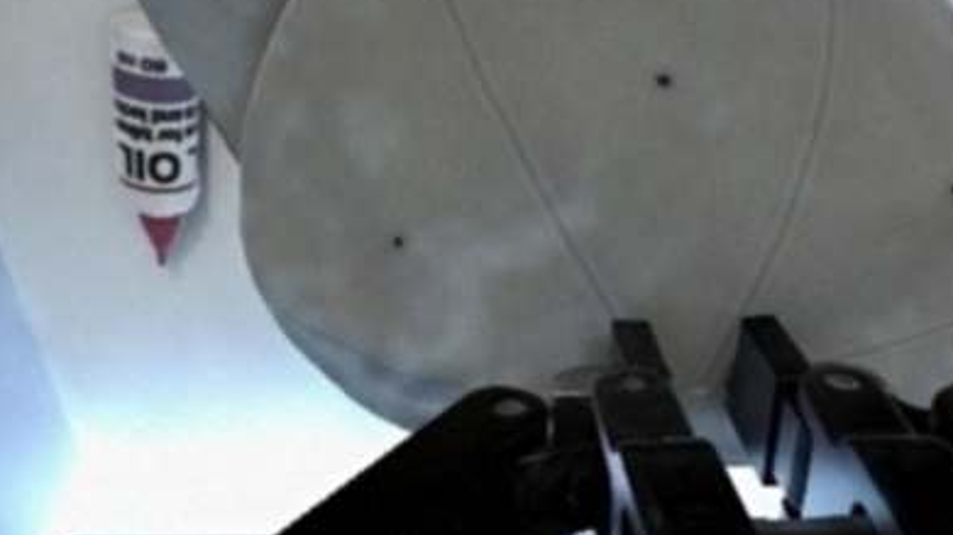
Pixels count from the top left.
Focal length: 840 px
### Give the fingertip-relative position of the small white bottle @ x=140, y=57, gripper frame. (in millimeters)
left by 219 millimetres, up by 25 millimetres and forward by 288 millimetres

